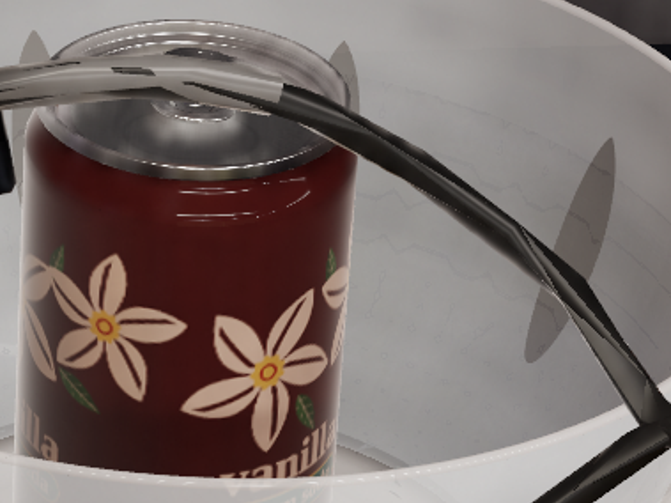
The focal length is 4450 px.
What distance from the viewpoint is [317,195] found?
2.450ft

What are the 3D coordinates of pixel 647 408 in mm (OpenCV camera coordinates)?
(43, 22, 620)

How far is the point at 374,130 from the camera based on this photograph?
0.62 meters

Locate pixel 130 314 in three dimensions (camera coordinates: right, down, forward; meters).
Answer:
(-0.035, 0.011, 0.748)

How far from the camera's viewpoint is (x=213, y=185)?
738 millimetres

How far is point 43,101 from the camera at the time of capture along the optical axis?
2.006 feet

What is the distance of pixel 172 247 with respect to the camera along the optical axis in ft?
2.43

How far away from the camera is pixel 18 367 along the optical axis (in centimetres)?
77.9

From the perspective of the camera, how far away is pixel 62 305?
0.76 m

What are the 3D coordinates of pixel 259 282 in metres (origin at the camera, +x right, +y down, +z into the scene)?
(-0.013, 0.005, 0.746)

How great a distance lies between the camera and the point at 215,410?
757mm

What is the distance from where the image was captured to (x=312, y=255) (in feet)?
2.47
